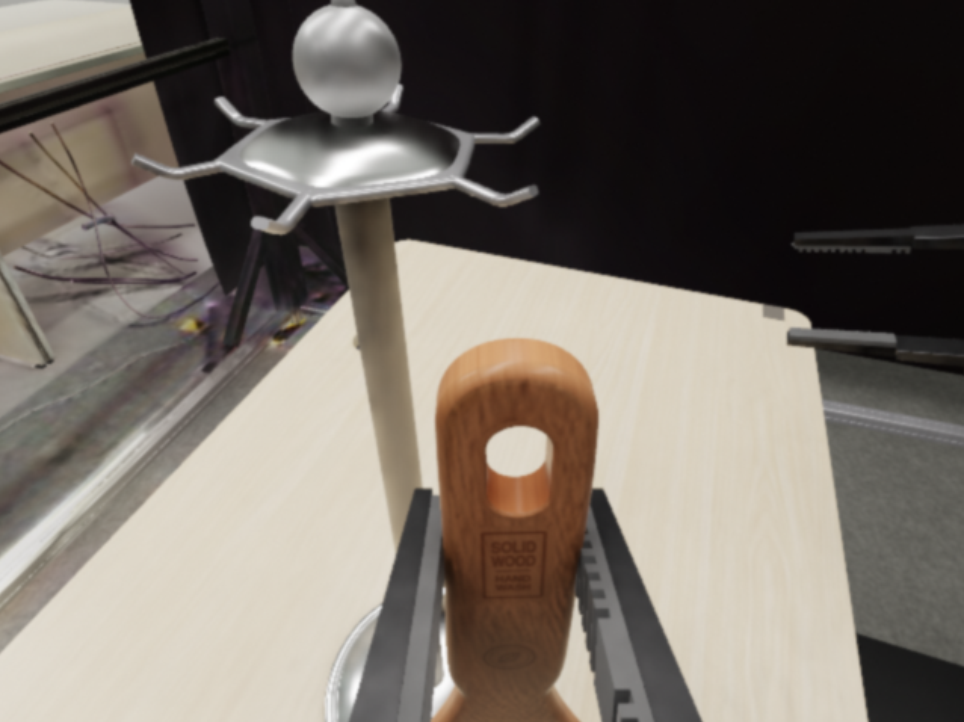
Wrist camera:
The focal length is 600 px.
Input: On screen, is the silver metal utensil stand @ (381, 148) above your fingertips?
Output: Yes.
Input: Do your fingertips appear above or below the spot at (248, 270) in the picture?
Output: Below.
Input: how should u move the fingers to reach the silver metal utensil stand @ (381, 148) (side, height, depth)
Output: Left: 1.4 inches, up: 2.9 inches, forward: 3.1 inches.
